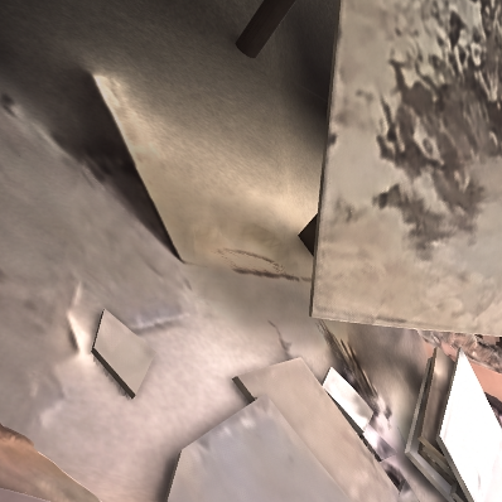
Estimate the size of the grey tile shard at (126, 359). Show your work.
Real size ≈ 6.9 cm
Edge pixels: (96, 333), (144, 375)
Size in the image = √((144 - 96)² + (375 - 333)²) = 64 px
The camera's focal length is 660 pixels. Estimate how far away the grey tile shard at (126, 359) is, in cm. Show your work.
Depth = focal length · real size / size in the image = 660 · 6.9 / 64 = 71.2 cm
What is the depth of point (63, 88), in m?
1.028
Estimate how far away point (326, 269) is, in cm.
80.7
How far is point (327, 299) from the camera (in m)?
0.814
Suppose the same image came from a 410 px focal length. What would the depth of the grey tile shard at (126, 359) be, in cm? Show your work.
Depth = focal length · real size / size in the image = 410 · 6.9 / 64 = 44.2 cm
